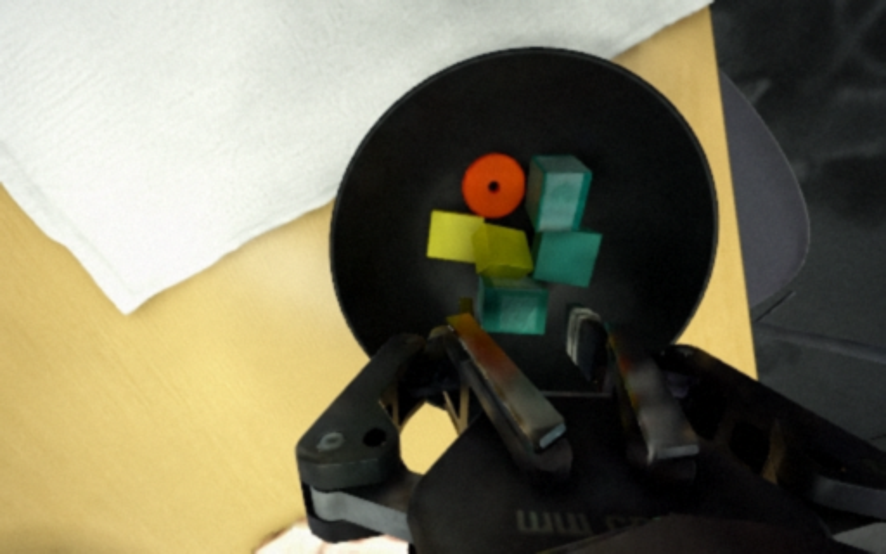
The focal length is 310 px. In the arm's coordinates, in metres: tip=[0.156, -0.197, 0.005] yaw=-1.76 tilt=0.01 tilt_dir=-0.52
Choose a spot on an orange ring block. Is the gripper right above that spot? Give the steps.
Orange ring block: pixel (514, 177)
Where the gripper would land: (515, 312)
Offset right in the image ≈ -0.001 m
Offset up in the image ≈ 0.071 m
Image right, in the arm's axes = (cos(yaw), sin(yaw)) = (cos(-1.76), sin(-1.76)) = (-0.188, -0.982)
Image up, in the arm's axes = (-sin(yaw), cos(yaw)) = (0.982, -0.188)
Move = offset right × image right + offset up × image up = -0.001 × (-0.188, -0.982) + 0.071 × (0.982, -0.188) = (0.070, -0.012) m
Goal = tip + move = (0.156, -0.197) + (0.070, -0.012) = (0.226, -0.209) m
Distance to move = √(0.070² + (-0.012)²) = 0.071 m
Lined up (within 0.02 m)? 0.071 ≥ 0.02, so no
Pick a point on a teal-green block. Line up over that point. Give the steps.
Teal-green block: pixel (561, 206)
Where the gripper would land: (515, 312)
Offset right in the image ≈ 0.020 m
Offset up in the image ≈ 0.057 m
Image right, in the arm's axes = (cos(yaw), sin(yaw)) = (cos(-1.76), sin(-1.76)) = (-0.188, -0.982)
Image up, in the arm's axes = (-sin(yaw), cos(yaw)) = (0.982, -0.188)
Move = offset right × image right + offset up × image up = 0.020 × (-0.188, -0.982) + 0.057 × (0.982, -0.188) = (0.052, -0.030) m
Goal = tip + move = (0.156, -0.197) + (0.052, -0.030) = (0.208, -0.227) m
Distance to move = √(0.052² + (-0.030)²) = 0.060 m
Lined up to begin with (within 0.02 m)? 0.060 ≥ 0.02, so no
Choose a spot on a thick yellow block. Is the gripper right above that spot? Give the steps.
Thick yellow block: pixel (511, 251)
Where the gripper would land: (515, 312)
Offset right in the image ≈ -0.002 m
Offset up in the image ≈ 0.031 m
Image right, in the arm's axes = (cos(yaw), sin(yaw)) = (cos(-1.76), sin(-1.76)) = (-0.188, -0.982)
Image up, in the arm's axes = (-sin(yaw), cos(yaw)) = (0.982, -0.188)
Move = offset right × image right + offset up × image up = -0.002 × (-0.188, -0.982) + 0.031 × (0.982, -0.188) = (0.031, -0.004) m
Goal = tip + move = (0.156, -0.197) + (0.031, -0.004) = (0.187, -0.201) m
Distance to move = √(0.031² + (-0.004)²) = 0.031 m
Lined up (within 0.02 m)? 0.031 ≥ 0.02, so no
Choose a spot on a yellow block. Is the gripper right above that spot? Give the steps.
Yellow block: pixel (457, 241)
Where the gripper would land: (515, 312)
Offset right in the image ≈ -0.033 m
Offset up in the image ≈ 0.032 m
Image right, in the arm's axes = (cos(yaw), sin(yaw)) = (cos(-1.76), sin(-1.76)) = (-0.188, -0.982)
Image up, in the arm's axes = (-sin(yaw), cos(yaw)) = (0.982, -0.188)
Move = offset right × image right + offset up × image up = -0.033 × (-0.188, -0.982) + 0.032 × (0.982, -0.188) = (0.038, 0.026) m
Goal = tip + move = (0.156, -0.197) + (0.038, 0.026) = (0.194, -0.171) m
Distance to move = √(0.038² + 0.026²) = 0.046 m
Lined up (within 0.02 m)? 0.046 ≥ 0.02, so no
